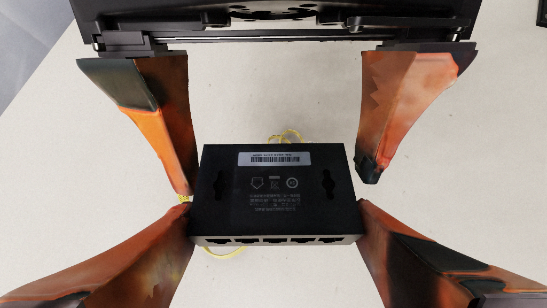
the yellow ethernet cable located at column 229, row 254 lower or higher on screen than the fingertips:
lower
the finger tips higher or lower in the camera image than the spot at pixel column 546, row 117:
lower
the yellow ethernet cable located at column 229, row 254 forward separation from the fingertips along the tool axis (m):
0.054
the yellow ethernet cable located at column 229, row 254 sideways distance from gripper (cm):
left: 3.9
